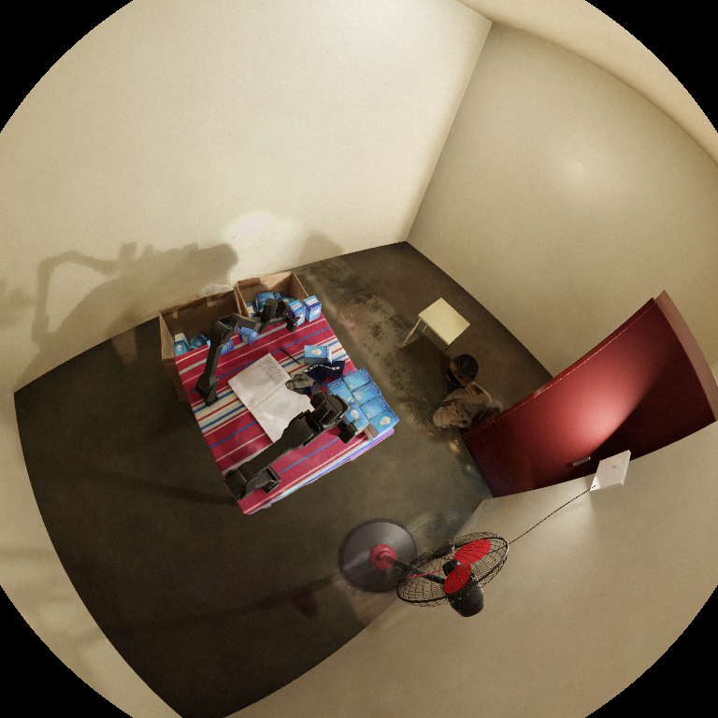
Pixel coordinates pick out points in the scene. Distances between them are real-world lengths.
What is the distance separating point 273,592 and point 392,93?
3580 millimetres

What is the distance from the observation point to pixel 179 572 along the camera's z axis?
1293mm

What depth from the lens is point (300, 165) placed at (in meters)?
1.822

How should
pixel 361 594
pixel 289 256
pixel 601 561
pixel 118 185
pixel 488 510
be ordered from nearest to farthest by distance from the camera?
pixel 601 561 → pixel 118 185 → pixel 361 594 → pixel 488 510 → pixel 289 256

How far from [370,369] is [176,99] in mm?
2361

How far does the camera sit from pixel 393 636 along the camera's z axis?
1.101 meters

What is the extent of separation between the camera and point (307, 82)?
124.6 centimetres

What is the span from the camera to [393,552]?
1617 mm

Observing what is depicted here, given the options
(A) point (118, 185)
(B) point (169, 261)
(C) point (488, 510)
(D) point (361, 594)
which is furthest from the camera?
(B) point (169, 261)

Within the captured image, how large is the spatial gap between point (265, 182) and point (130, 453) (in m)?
2.214

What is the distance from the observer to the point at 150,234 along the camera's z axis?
156.1cm

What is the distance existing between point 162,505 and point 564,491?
96.90 inches

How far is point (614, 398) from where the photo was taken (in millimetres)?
993

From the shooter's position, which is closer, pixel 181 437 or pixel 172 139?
pixel 172 139

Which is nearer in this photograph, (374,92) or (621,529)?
(621,529)

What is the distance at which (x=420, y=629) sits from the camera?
1.026 meters

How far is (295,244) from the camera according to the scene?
250.3 cm

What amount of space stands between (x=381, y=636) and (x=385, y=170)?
3.494 m

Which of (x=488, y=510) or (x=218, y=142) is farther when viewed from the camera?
(x=488, y=510)

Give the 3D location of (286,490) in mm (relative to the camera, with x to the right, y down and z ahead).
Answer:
(-294, 534, 1082)

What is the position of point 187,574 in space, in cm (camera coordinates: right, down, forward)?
(-111.7, 140.4, 130.5)

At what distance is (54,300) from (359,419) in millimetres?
2399

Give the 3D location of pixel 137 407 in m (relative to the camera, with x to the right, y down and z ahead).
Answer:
(-1.693, 0.369, 1.773)
